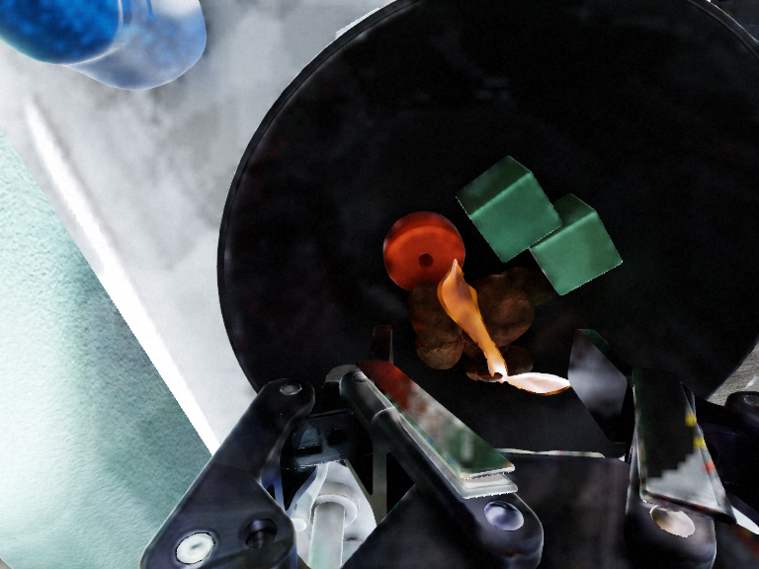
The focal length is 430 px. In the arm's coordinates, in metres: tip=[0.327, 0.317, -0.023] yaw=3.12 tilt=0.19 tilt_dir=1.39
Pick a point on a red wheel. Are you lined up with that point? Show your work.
Red wheel: at (411, 254)
Spot straight below the gripper: (476, 338)
Gap right in the picture: about -0.027 m
Gap up in the picture: about 0.029 m
Picture right, in the arm's axes = (cos(yaw), sin(yaw)) = (cos(3.12), sin(3.12)) = (-1.000, 0.022)
Picture up, in the arm's axes = (-sin(yaw), cos(yaw)) = (-0.022, -1.000)
Move = gap right * picture right + gap up * picture up = -0.027 * (-1.000, 0.022) + 0.029 * (-0.022, -1.000) = (0.026, -0.030) m
Goal = tip + move = (0.327, 0.317) + (0.026, -0.030) = (0.353, 0.287) m
Length of the move = sqrt(0.026^2 + (-0.030)^2) = 0.040 m
Lined up (within 0.02 m)? 0.040 >= 0.02, so no
